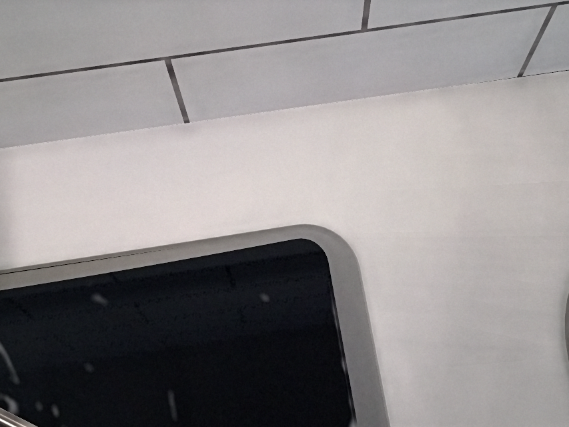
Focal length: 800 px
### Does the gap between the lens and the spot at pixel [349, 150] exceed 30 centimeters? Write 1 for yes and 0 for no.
0

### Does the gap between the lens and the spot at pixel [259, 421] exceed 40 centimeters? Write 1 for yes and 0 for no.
0

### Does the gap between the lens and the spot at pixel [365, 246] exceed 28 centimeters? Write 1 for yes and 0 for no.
0

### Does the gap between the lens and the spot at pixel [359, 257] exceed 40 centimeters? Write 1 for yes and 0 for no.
0

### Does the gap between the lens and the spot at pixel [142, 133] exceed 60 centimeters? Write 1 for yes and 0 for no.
0

